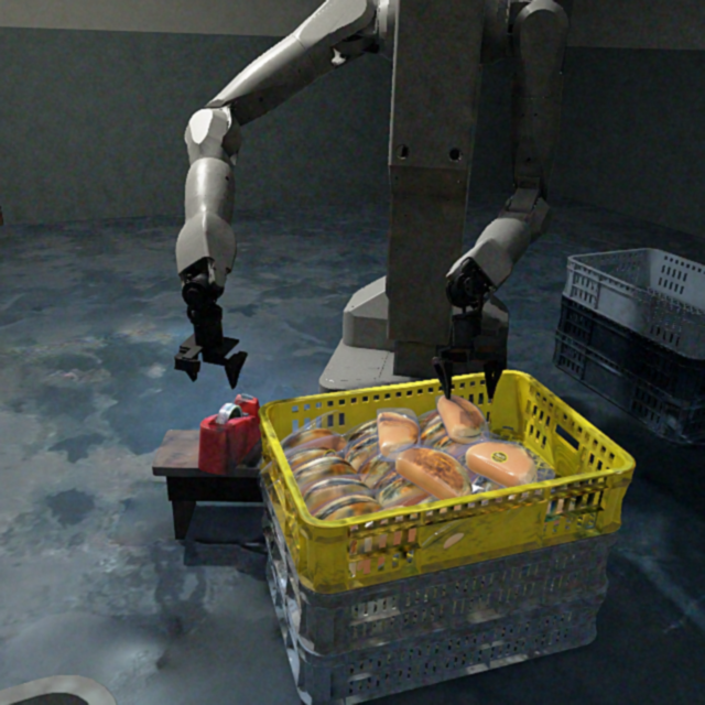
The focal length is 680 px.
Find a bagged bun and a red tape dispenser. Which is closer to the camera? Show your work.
Bagged bun: pixel (453, 476), depth ≈ 119.6 cm
Red tape dispenser: pixel (227, 445), depth ≈ 147.0 cm
Comparison: 119.6 < 147.0
Answer: bagged bun
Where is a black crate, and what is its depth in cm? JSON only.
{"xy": [680, 412], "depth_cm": 205.9}
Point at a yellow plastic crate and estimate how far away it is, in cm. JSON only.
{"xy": [332, 572], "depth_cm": 109.7}
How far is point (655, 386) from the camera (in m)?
2.099
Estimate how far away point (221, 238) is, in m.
1.377
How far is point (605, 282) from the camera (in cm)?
225.7
